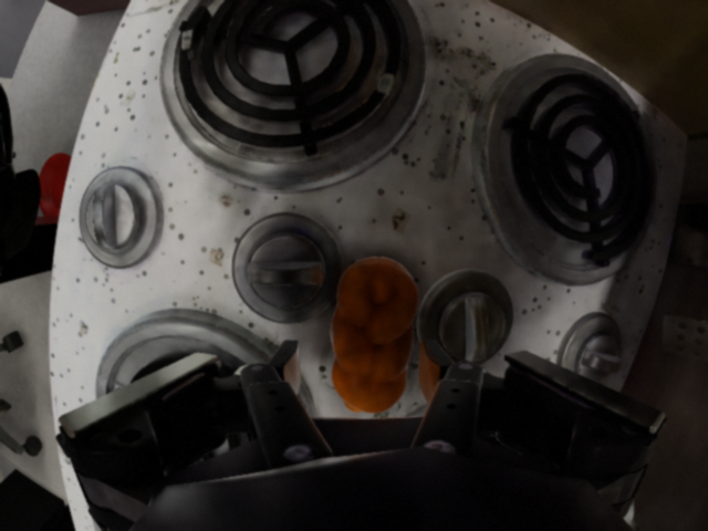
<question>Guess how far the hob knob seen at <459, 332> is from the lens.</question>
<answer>16.9 cm.</answer>
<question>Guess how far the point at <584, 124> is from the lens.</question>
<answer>15.1 cm.</answer>
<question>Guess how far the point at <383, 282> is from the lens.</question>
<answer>15.3 cm.</answer>
